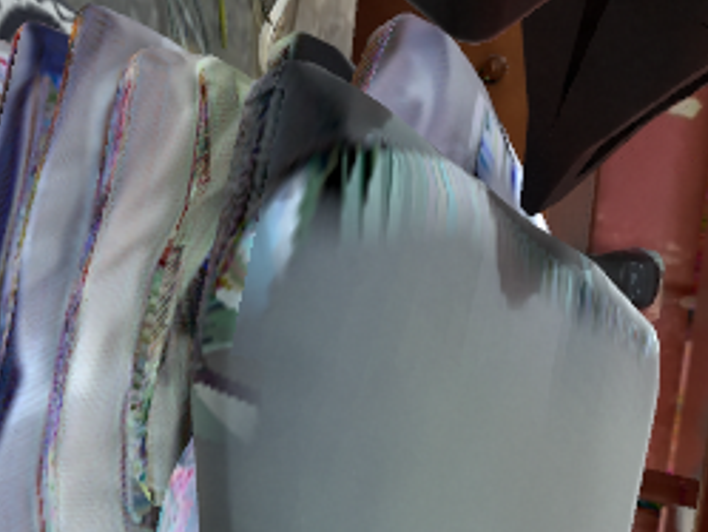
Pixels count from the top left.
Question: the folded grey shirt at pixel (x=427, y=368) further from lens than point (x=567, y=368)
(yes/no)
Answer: No.

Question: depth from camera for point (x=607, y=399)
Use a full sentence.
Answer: Seen from the camera, point (x=607, y=399) lies at a depth of 8.1 in.

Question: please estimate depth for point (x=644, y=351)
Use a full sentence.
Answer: The picture puts point (x=644, y=351) at a depth of 9.9 in.

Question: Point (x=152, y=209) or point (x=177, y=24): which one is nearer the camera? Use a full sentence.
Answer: Between point (x=152, y=209) and point (x=177, y=24), the one more in the foreground is point (x=152, y=209).

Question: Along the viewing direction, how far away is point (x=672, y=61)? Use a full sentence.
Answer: The camera is separated from point (x=672, y=61) by 4.8 in.

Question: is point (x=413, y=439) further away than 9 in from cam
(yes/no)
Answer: No.

